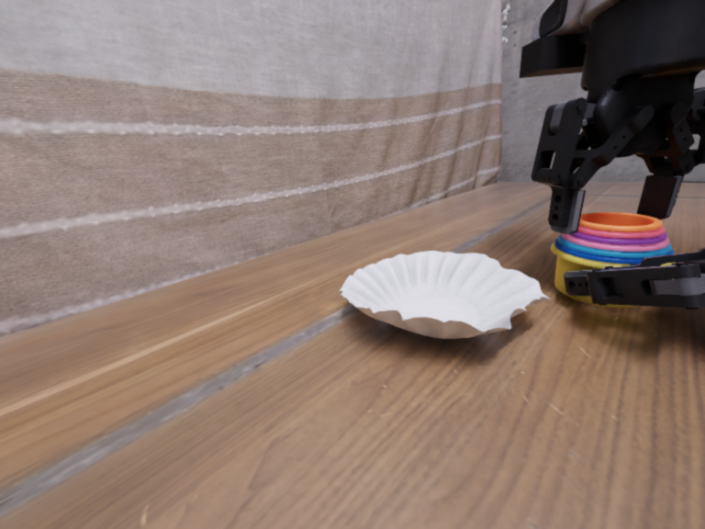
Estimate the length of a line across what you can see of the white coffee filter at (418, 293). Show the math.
Real size: about 16.7 cm
Edges: (340, 288), (542, 301)
Size in pixels = sqrt((542 - 340)^2 + (301 - 288)^2) = 202 px
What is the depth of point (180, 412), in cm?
19.1
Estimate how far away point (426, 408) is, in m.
0.174
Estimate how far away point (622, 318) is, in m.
0.236
